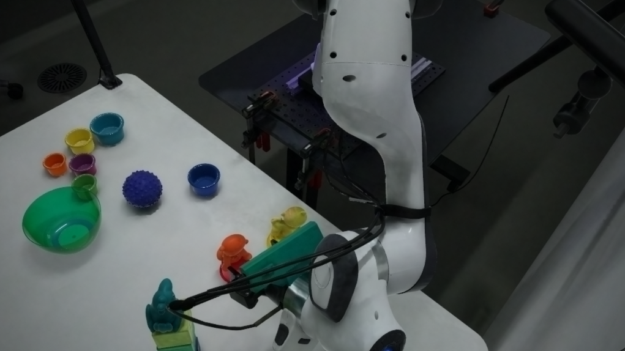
Need depth of the orange toy at x=228, y=248 from the camera. I need it in cm. About 95.4cm
Give me the depth of the spot at x=527, y=121. I need it in cm. About 230.9cm
Let me know the depth of the yellow toy at x=290, y=225. I need it in cm. About 102.0cm
Please give distance of the yellow toy at x=290, y=225 from the purple cup at x=85, y=161. I need it in cm. About 55.2cm
